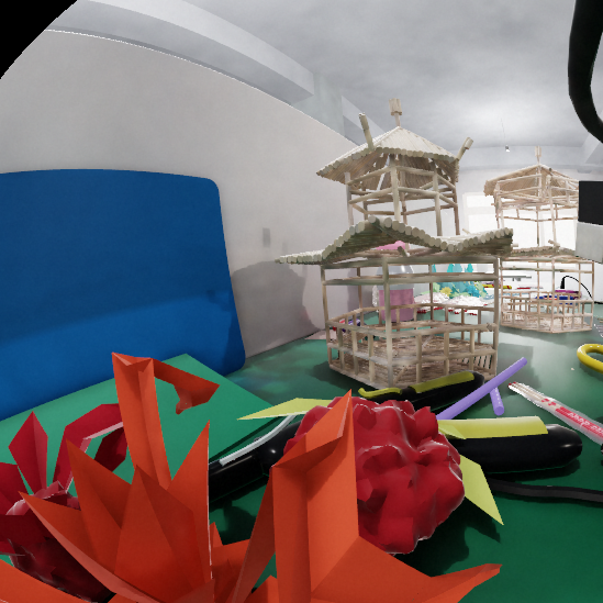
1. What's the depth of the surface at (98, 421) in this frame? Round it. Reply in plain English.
The surface at (98, 421) sits about 10 cm away.
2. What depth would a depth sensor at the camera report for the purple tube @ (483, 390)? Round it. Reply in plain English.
About 17 cm.
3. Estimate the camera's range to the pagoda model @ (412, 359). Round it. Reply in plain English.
It's 21 cm away.
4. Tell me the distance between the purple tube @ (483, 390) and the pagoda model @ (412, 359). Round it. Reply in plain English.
I'd say 6 cm.
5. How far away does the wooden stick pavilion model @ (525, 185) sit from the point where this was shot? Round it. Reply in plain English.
Its depth is about 40 cm.
